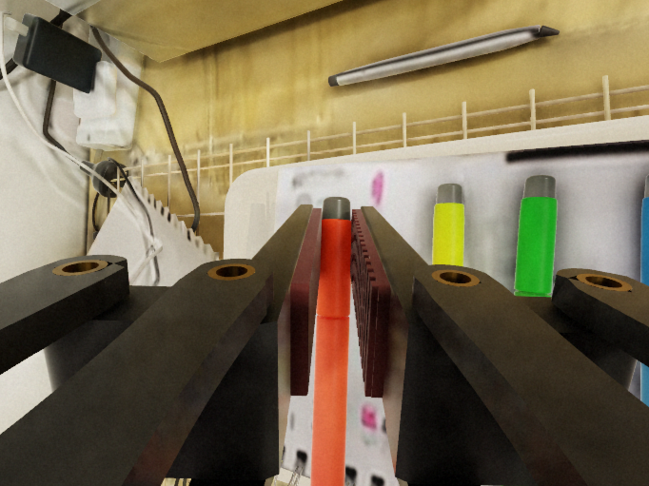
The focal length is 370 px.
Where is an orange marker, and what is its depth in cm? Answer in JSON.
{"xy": [327, 421], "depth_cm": 11.9}
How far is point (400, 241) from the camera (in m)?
0.08
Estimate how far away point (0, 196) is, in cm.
33.7
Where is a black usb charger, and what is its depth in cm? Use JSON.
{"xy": [63, 60], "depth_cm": 31.5}
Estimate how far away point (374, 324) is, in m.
0.06
